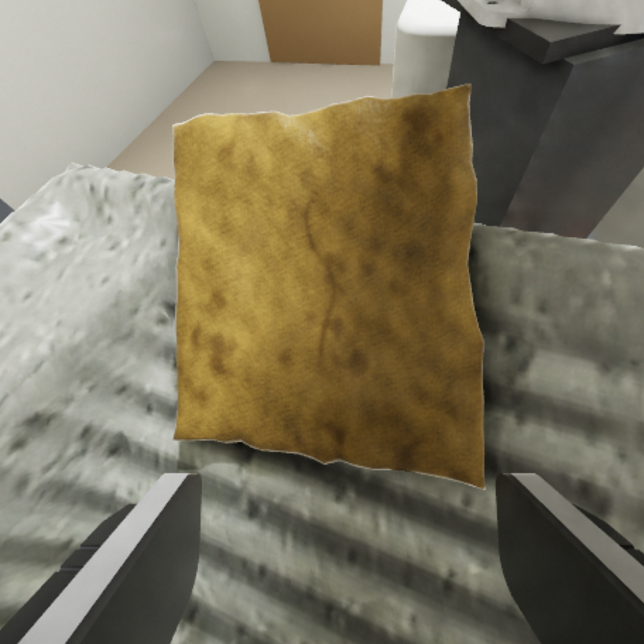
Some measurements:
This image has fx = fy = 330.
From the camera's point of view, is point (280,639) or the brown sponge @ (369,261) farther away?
Point (280,639)
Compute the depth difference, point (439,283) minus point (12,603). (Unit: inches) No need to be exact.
-2 inches
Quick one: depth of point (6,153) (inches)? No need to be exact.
50 inches
